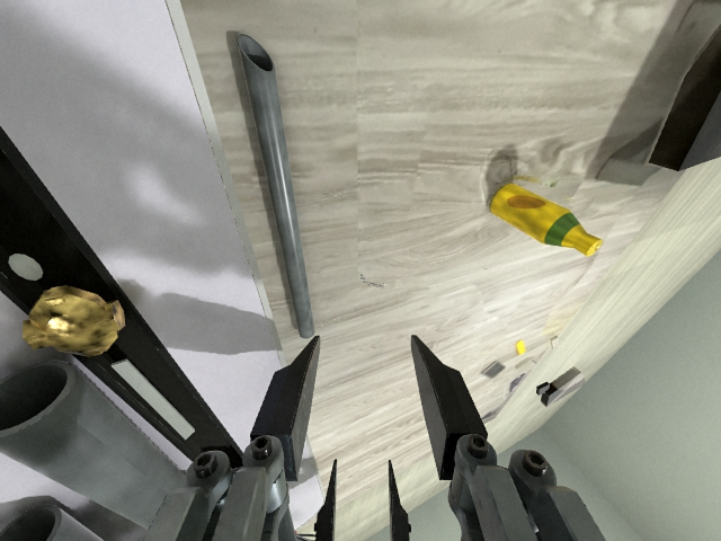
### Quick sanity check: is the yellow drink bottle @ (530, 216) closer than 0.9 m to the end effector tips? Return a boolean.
true

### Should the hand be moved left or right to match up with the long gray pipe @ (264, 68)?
left

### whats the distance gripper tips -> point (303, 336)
0.35 m

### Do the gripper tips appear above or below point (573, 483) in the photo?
above

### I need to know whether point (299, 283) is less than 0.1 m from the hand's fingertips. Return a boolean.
false

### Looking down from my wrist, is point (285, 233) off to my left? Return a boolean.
true

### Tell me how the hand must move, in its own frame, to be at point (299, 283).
left by 0.09 m / down by 0.08 m / forward by 0.24 m

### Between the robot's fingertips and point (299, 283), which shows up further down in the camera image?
the robot's fingertips

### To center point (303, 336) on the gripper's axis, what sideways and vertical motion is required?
left by 0.09 m / down by 0.19 m

